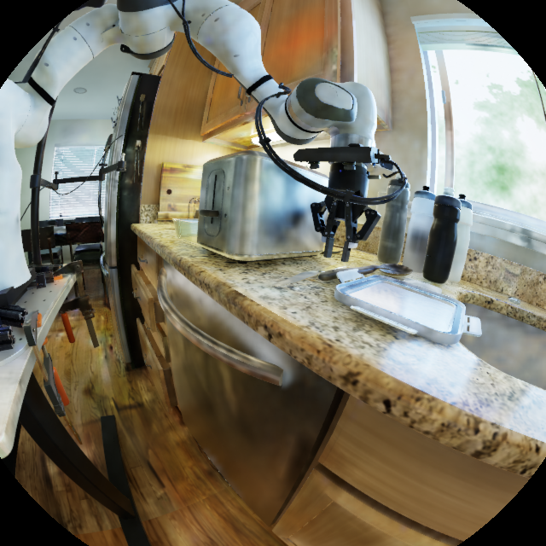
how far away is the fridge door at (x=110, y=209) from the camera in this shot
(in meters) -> 0.898
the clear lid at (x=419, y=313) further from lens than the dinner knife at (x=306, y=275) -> Nope
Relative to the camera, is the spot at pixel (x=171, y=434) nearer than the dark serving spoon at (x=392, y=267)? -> Nope
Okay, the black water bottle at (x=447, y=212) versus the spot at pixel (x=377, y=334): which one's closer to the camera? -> spot at pixel (x=377, y=334)
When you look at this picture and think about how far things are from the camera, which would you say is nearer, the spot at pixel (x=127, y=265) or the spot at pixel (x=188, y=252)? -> spot at pixel (x=188, y=252)
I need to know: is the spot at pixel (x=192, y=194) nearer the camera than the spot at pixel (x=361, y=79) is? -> Nope
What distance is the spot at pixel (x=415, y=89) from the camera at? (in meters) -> 0.514
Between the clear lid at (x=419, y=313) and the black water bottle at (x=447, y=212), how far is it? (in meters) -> 0.308
